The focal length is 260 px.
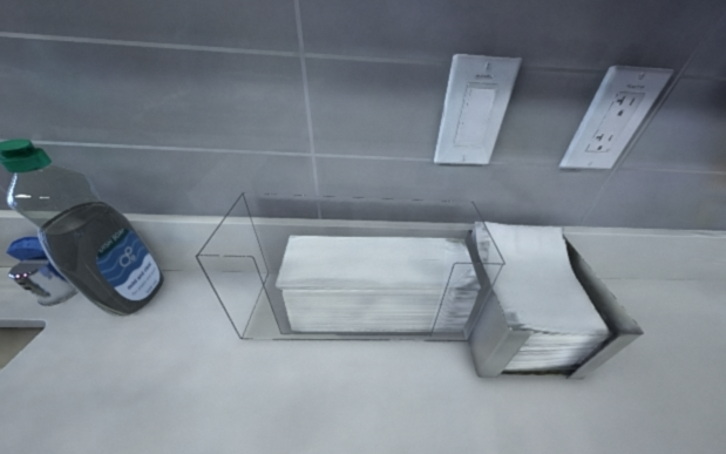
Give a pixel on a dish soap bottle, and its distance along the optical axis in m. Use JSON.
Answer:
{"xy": [74, 251], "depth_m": 0.317}

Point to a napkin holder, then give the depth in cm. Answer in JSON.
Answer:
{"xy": [484, 345], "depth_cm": 29.6}

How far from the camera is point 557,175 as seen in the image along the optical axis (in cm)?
33.3

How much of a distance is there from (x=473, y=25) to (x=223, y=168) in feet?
1.050

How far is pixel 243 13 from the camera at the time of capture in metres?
0.254

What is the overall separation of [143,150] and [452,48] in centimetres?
36.8

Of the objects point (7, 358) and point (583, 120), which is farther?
point (7, 358)

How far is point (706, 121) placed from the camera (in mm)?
281

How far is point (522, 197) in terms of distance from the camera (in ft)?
1.169

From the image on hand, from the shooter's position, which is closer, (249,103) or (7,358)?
(249,103)

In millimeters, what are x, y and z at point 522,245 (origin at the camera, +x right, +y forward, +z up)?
(220, 340, -27)

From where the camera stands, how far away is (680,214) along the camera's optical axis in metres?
0.360

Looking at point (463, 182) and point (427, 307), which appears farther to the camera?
point (463, 182)

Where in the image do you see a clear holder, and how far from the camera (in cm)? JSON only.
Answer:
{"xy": [236, 277], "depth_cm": 28.4}

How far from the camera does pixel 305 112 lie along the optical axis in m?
0.303

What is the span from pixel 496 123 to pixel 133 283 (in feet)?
1.656

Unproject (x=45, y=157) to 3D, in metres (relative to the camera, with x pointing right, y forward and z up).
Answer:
(-0.309, 0.291, 0.067)

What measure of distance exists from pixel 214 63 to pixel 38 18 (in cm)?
14.6

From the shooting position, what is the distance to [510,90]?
0.887ft

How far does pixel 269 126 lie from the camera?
0.315m
